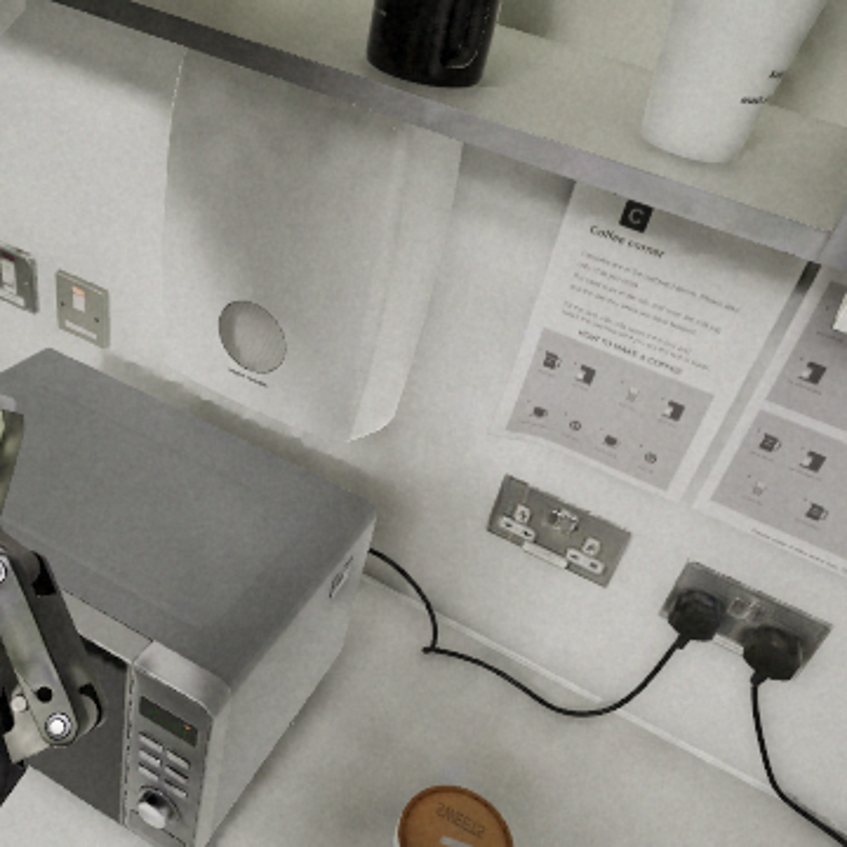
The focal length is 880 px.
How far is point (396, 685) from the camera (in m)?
1.011
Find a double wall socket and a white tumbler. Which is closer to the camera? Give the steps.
Double wall socket: pixel (589, 542), depth ≈ 94.1 cm
White tumbler: pixel (721, 41), depth ≈ 47.5 cm
Depths: 47.5 < 94.1
Answer: white tumbler
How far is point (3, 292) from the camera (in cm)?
121.0
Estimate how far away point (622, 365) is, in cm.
83.2
